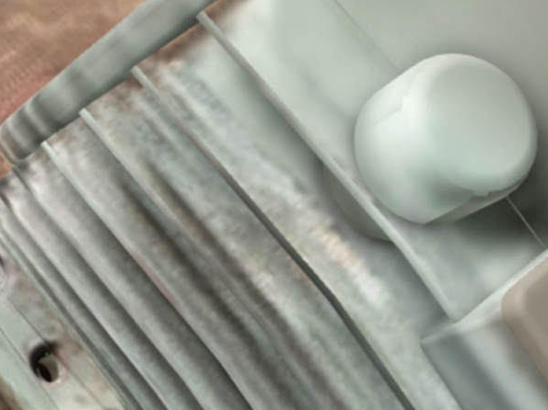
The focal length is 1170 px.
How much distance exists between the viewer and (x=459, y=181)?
289 mm

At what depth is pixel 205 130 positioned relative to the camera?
30.8cm

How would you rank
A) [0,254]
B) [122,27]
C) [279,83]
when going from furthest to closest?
[0,254], [122,27], [279,83]

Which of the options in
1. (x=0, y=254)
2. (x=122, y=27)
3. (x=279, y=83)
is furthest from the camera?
(x=0, y=254)

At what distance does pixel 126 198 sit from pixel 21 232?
0.047m

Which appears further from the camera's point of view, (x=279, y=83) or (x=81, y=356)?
(x=81, y=356)

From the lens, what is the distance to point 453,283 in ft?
1.010

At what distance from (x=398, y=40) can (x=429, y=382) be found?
91mm

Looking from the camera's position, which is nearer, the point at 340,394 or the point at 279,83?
the point at 279,83

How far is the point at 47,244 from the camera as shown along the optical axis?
345mm

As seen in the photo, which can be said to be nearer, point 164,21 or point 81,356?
point 164,21

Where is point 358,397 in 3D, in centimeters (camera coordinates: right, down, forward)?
(2.3, 5.3, 32.7)

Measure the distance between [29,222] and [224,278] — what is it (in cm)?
6.6

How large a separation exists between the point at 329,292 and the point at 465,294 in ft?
0.115

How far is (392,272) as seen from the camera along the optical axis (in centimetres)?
32.2

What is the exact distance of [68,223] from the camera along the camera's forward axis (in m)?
0.335

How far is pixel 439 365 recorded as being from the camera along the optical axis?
317 millimetres

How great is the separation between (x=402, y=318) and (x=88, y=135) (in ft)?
0.330

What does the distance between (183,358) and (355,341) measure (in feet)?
0.164

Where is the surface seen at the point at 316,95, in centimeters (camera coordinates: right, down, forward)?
(1.1, -2.9, 30.4)

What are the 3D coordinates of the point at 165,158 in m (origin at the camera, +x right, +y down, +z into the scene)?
(-0.030, -0.013, 0.319)

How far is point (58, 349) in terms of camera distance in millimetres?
429

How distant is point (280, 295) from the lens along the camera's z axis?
325 millimetres
